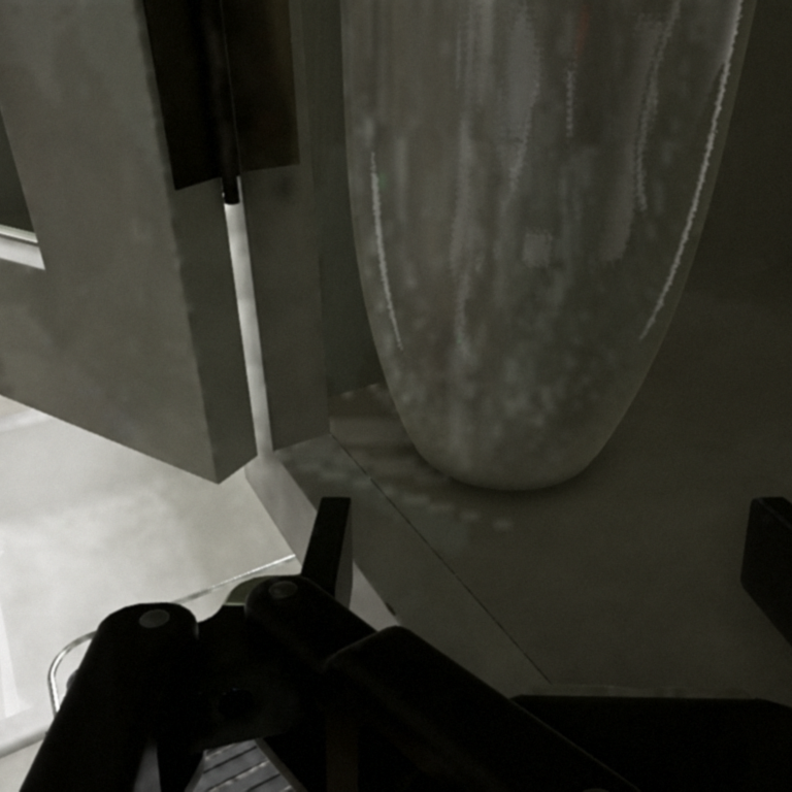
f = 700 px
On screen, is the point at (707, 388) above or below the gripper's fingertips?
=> The point at (707, 388) appears above the gripper's fingertips in the image.
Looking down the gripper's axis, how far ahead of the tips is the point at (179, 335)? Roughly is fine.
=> The point at (179, 335) is 0.03 m ahead.
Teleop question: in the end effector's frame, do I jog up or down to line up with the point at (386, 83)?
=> The gripper should go up.
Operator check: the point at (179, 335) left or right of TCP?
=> Left, that's it.
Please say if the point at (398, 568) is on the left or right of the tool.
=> From what I can see, left.
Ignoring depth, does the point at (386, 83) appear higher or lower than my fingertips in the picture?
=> The point at (386, 83) is higher in the picture.
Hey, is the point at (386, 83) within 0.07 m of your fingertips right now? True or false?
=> False.
